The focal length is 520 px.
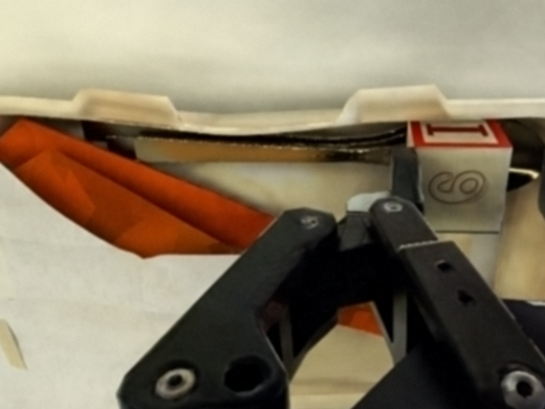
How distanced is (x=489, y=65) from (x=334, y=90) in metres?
0.06

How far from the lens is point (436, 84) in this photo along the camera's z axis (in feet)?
0.59

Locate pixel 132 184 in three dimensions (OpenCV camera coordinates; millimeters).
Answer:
(-51, -10, 212)

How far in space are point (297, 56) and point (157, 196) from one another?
0.258 ft

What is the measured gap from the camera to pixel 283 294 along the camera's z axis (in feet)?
0.33

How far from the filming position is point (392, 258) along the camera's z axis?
10.2 cm

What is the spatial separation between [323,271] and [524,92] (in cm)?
11.7

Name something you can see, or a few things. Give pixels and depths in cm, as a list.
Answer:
- white tissue (66, 315): 22.9 cm

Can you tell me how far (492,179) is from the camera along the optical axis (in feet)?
0.49

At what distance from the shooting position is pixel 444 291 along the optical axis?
0.09m

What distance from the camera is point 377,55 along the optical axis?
179mm

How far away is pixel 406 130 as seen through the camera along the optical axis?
0.19 m

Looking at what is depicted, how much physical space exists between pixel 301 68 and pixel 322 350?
0.13 meters

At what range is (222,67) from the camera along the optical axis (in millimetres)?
191

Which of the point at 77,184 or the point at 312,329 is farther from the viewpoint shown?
the point at 77,184

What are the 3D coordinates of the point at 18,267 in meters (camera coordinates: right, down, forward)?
(-0.087, 0.020, 0.206)

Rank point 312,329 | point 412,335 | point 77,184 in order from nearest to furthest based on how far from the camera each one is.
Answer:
point 412,335
point 312,329
point 77,184
